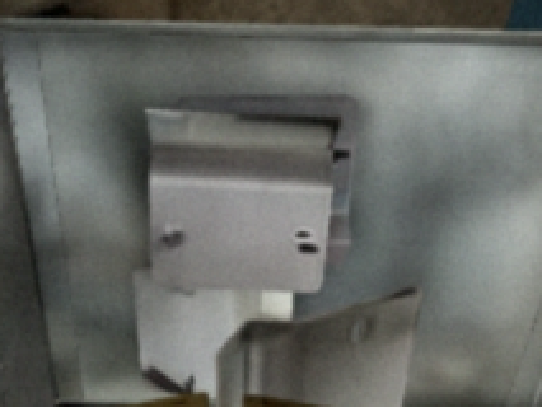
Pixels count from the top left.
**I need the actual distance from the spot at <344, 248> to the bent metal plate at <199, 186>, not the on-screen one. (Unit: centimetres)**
About 5.5 cm.

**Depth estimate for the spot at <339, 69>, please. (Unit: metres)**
It's 0.137 m away.

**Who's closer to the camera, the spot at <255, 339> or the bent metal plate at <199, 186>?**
That would be the spot at <255, 339>.

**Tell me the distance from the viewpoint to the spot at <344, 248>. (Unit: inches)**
Approximately 5.8 in.

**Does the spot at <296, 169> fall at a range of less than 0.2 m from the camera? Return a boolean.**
True

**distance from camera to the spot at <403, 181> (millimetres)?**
About 152 mm from the camera.

